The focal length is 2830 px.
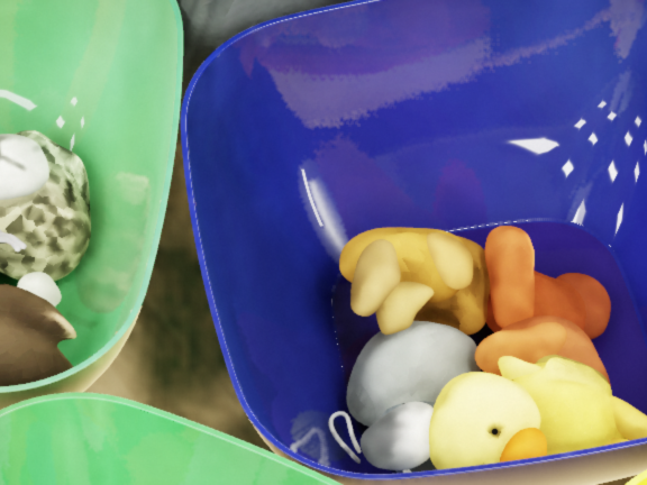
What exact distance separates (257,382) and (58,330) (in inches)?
2.67

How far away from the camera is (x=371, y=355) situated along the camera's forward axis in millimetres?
939

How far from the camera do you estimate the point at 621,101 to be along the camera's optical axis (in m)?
0.999

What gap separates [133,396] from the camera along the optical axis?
975 millimetres

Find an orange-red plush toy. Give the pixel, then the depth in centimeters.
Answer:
(531, 322), 94.3 centimeters

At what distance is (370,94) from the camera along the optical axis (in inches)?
39.02

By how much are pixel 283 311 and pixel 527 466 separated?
139 millimetres

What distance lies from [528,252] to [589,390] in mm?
69

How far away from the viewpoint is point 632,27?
987 millimetres

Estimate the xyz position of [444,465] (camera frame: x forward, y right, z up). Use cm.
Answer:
(89.6, 3.8, -7.1)

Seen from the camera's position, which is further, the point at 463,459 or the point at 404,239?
the point at 404,239

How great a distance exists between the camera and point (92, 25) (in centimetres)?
100.5

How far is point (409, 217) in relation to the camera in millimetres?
1007

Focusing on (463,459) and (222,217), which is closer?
(463,459)

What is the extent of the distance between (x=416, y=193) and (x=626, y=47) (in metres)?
0.090

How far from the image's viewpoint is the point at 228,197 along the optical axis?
963mm

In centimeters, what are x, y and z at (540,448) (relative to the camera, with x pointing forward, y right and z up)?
(88.1, 6.8, -6.4)

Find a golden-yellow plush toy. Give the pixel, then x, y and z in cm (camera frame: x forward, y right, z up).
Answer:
(404, 289), at (93.9, 2.7, -1.5)
